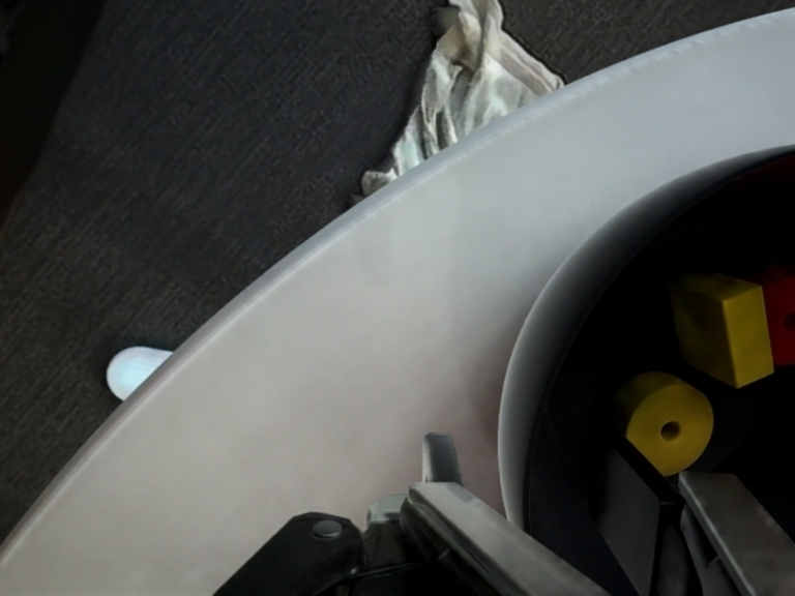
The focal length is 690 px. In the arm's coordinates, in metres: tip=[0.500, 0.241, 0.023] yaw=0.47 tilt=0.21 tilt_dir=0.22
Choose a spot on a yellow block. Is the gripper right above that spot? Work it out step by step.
Yellow block: pixel (728, 322)
Spot straight below the gripper: (437, 372)
Gap right in the picture ~ 0.085 m
Gap up in the picture ~ 0.024 m
Picture right, in the arm's axes = (cos(yaw), sin(yaw)) = (cos(0.47), sin(0.47)) = (0.892, 0.453)
Picture up, in the arm's axes = (-sin(yaw), cos(yaw)) = (-0.453, 0.892)
Move = gap right * picture right + gap up * picture up = 0.085 * (0.892, 0.453) + 0.024 * (-0.453, 0.892) = (0.065, 0.060) m
Target = tip + move = (0.500, 0.241) + (0.065, 0.060) = (0.565, 0.301) m
Distance to move = sqrt(0.065**2 + 0.060**2) = 0.088 m
Lined up (within 0.02 m)? 0.088 >= 0.02, so no
